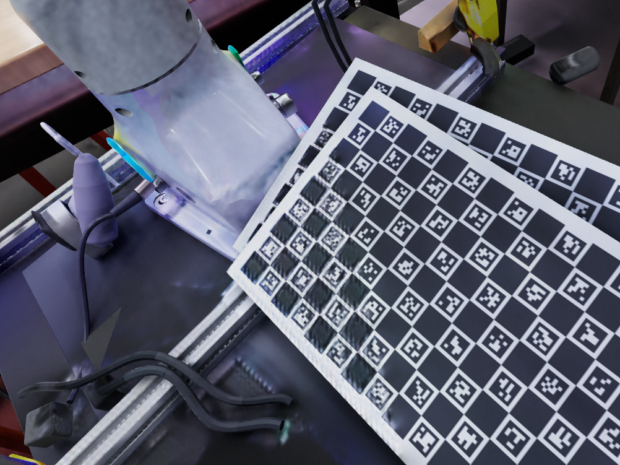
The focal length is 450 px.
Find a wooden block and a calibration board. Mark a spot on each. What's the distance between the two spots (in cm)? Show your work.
Wooden block: at (445, 24), depth ≈ 47.4 cm
Calibration board: at (415, 241), depth ≈ 33.3 cm
Gap across the image ≈ 22.0 cm
Depth gap = 47.4 - 33.3 = 14.1 cm
Straight-line distance = sqrt(gap across the image^2 + depth gap^2) = sqrt(22.0^2 + 14.1^2) = 26.1 cm
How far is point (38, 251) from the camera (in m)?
0.490
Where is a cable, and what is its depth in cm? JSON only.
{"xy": [187, 391], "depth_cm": 33.6}
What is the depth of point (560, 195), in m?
0.320
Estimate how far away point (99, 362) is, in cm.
39.3
